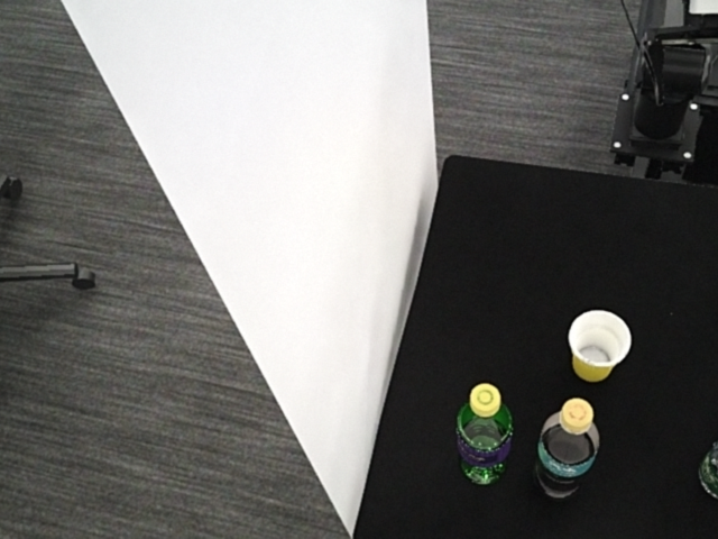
dist the surface at (x=25, y=142) to the green soda bottle seen at (x=486, y=423) = 190 centimetres
direct distance the yellow cup seen at (x=596, y=328)–the dark cola bottle seen at (x=578, y=446) = 25 centimetres
range to the surface at (x=72, y=190) = 236 centimetres
